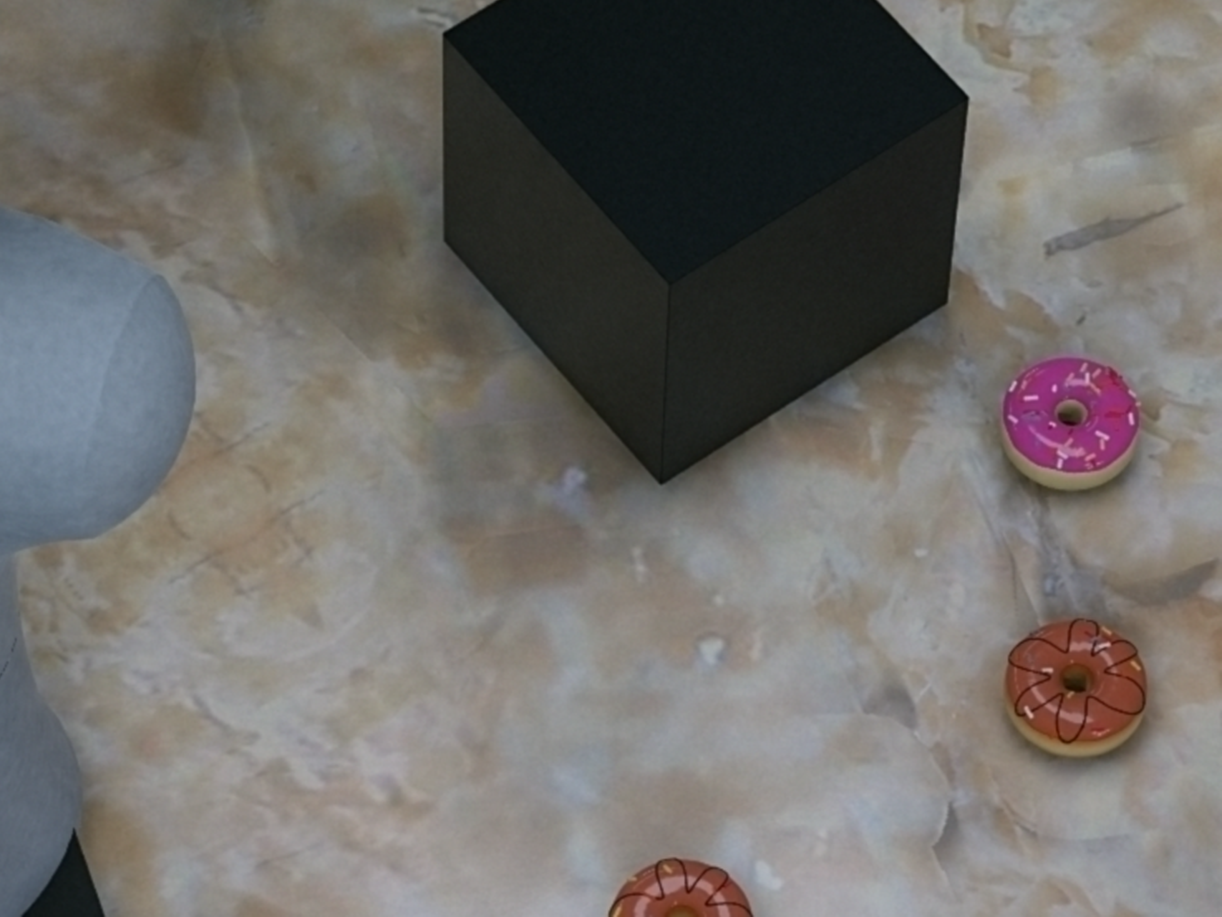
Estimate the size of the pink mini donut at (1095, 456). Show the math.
Real size ~ 5.5 cm
Edges: (999, 423), (1140, 423)
Apparent size = 1140 - 999 = 141 px
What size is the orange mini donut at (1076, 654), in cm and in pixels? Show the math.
Real size ~ 5.5 cm
Edges: (1003, 688), (1147, 688)
Apparent size = 1147 - 1003 = 144 px
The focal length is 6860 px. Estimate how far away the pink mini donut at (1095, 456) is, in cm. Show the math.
Depth = focal length * real size / apparent size = 6860 * 5.5 / 141 = 267.6 cm
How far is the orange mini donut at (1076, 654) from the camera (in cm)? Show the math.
Depth = focal length * real size / apparent size = 6860 * 5.5 / 144 = 262.0 cm
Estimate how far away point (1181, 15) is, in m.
2.827
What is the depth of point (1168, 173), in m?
2.784
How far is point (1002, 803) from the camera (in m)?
2.625
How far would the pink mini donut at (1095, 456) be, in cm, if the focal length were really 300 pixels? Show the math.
Depth = focal length * real size / apparent size = 300 * 5.5 / 141 = 11.7 cm
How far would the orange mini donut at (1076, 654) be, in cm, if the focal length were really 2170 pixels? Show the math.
Depth = focal length * real size / apparent size = 2170 * 5.5 / 144 = 82.9 cm
